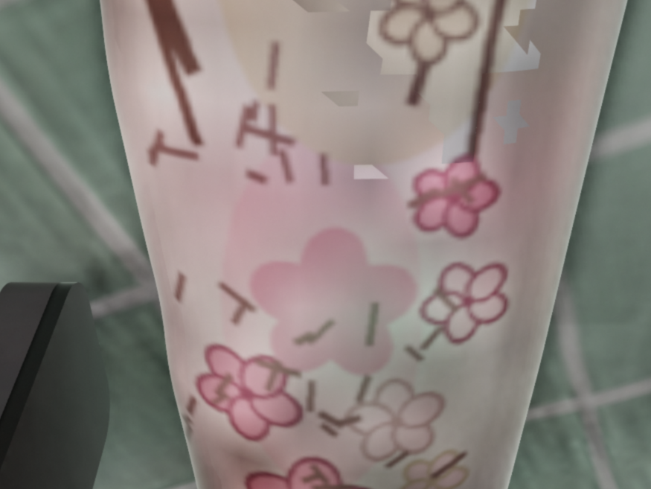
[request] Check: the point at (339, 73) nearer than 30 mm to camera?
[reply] No
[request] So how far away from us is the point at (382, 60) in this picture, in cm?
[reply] 6.3 cm
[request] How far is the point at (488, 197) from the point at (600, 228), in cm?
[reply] 3.2 cm
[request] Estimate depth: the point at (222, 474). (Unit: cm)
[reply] 8.4 cm
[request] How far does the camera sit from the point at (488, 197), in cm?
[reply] 6.9 cm
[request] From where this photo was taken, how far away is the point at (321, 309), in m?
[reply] 0.072 m
